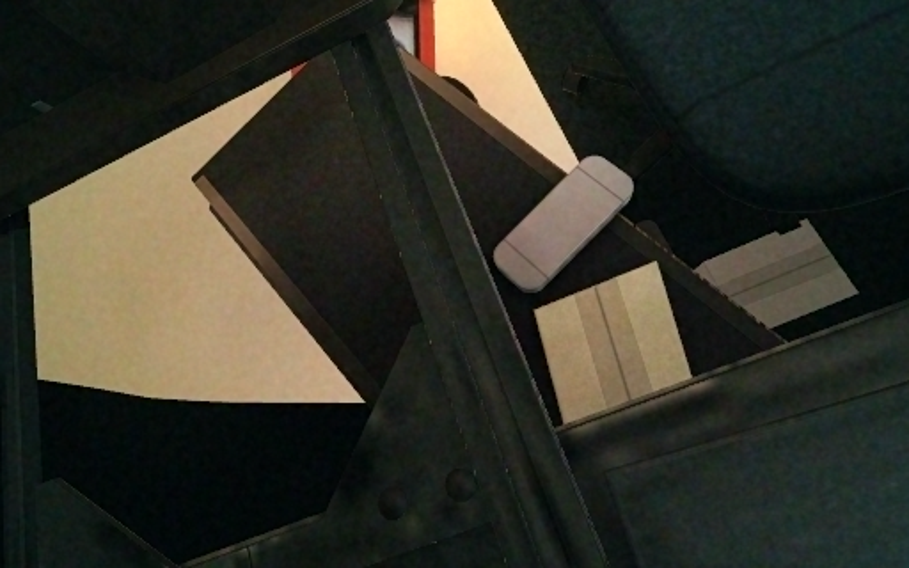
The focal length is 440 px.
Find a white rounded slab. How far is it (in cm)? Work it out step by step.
Position in the image: (577, 208)
Edge pixels: (508, 278), (618, 168)
Apparent size = sqrt((618 - 508)^2 + (278 - 168)^2) = 156 px
Real size ≈ 10.0 cm
Depth = focal length * real size / apparent size = 440 * 10.0 / 156 = 28.2 cm
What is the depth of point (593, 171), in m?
0.285
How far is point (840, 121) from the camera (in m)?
0.364
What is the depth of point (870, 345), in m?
0.105
